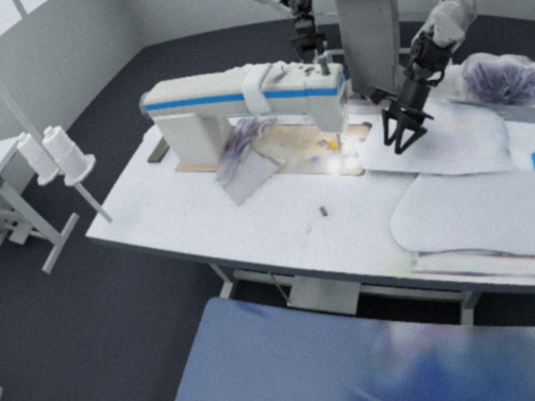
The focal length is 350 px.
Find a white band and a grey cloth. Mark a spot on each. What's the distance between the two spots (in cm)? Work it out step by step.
White band: pixel (252, 86), depth: about 66.0 cm
Grey cloth: pixel (243, 184), depth: about 80.8 cm
Offset in the image plane: about 19.3 cm
Depth offset = 80.8 - 66.0 = 14.8 cm
Distance = sqrt(offset in the image plane^2 + depth offset^2) = sqrt(19.3^2 + 14.8^2) = 24.3 cm
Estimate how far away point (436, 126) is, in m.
0.809
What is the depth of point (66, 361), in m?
1.366
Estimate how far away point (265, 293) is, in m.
1.452
